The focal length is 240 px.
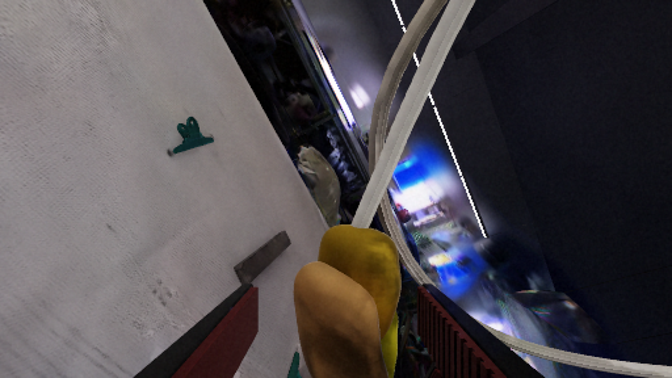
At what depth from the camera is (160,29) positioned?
636 millimetres

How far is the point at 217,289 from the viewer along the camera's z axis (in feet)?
1.558

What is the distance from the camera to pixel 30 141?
0.315 metres

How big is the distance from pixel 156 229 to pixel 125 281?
0.311ft

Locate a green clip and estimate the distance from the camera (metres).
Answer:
[189,139], 0.549 metres

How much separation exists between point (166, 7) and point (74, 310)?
2.615 ft

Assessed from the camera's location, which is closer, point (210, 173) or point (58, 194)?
point (58, 194)

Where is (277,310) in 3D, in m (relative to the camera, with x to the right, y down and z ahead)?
(-0.145, 0.301, 0.606)

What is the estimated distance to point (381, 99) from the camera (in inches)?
4.95

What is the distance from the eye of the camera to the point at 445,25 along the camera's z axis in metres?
0.094

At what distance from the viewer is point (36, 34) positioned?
1.213ft

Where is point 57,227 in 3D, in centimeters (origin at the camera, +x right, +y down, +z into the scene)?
(-34.8, 4.8, 30.4)

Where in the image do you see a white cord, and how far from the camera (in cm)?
(399, 131), 10.5 cm

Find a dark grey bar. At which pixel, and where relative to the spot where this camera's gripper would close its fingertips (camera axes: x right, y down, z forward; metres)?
[260, 260], offset (-0.184, 0.118, 0.472)

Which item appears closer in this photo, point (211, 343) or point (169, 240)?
point (211, 343)

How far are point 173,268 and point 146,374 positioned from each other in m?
0.436

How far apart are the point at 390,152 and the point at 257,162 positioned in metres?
0.760

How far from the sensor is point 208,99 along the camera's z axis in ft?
2.297

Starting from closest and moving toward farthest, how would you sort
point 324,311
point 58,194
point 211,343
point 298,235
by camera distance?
1. point 211,343
2. point 324,311
3. point 58,194
4. point 298,235

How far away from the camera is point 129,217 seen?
1.261ft
